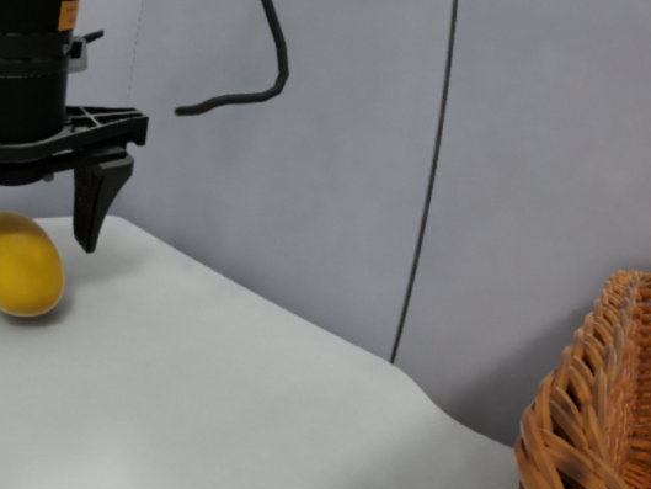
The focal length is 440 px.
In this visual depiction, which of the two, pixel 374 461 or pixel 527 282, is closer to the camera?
pixel 374 461

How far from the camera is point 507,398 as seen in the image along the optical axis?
21.4cm

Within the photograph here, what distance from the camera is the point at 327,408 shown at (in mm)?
202

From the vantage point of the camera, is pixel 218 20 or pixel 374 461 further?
pixel 218 20

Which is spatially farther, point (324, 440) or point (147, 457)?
point (324, 440)

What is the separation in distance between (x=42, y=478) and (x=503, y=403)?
21.9cm

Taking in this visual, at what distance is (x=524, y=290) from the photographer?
205 millimetres

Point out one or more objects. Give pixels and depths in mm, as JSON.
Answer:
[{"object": "yellow mango", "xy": [30, 270], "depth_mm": 194}]

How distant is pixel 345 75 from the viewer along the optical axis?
0.262 meters

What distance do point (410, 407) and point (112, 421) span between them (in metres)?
0.143

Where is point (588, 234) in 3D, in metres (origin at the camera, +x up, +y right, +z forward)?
(0.003, 0.125, 0.181)

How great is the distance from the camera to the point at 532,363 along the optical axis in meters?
0.204

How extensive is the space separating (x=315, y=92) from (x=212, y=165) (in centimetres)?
12.7

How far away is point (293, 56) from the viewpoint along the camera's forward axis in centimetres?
28.8

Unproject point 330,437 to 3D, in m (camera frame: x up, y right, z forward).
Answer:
(-0.085, 0.003, 0.180)

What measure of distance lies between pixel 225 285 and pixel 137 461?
0.202 metres

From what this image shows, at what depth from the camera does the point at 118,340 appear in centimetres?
22.4

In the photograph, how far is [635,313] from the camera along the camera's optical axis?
0.145 meters
